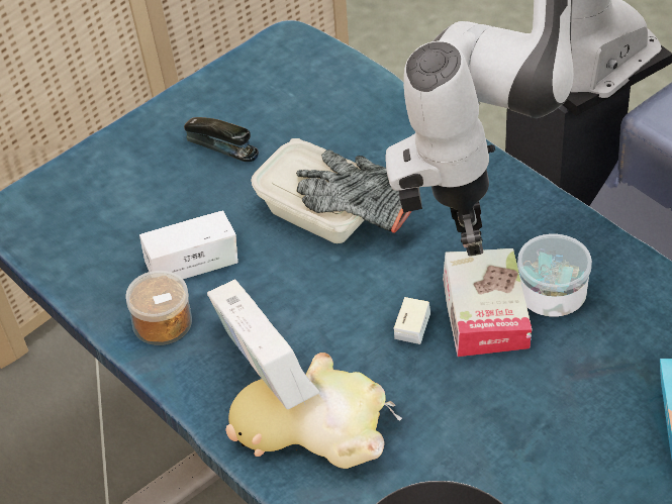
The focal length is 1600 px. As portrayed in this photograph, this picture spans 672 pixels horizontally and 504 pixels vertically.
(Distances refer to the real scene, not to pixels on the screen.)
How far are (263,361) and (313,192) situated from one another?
1.331ft

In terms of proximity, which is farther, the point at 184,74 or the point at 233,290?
the point at 184,74

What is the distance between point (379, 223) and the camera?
2.296m

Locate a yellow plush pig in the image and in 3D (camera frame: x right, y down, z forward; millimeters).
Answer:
(255, 410), at (-104, 205, 2062)

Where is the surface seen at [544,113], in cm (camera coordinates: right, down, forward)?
(25.8, -17.1, 198.7)

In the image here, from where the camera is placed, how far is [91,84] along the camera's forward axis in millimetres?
2995

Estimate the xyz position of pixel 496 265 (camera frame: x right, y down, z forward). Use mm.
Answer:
(226, 18, 2249)

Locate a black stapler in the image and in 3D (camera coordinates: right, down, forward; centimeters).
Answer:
[219,141], at (-18.2, -17.3, 250.6)

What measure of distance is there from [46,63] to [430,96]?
1.152 m

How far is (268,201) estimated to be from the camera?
2.358 meters

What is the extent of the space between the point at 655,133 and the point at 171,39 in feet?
3.490

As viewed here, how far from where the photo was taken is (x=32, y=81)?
2870 millimetres

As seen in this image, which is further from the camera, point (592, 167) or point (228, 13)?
point (228, 13)

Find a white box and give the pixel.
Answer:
(206, 253)

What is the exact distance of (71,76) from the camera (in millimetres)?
2942

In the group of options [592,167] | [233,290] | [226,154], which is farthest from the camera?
[592,167]

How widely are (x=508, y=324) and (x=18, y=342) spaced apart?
1349 mm

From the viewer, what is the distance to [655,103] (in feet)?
8.168

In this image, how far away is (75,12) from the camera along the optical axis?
2.872 meters

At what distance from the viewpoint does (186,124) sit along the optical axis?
250.2cm

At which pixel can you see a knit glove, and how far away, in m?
[368,183], 2.323 m

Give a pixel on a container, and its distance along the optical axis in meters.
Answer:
[315, 228], 2.349 meters
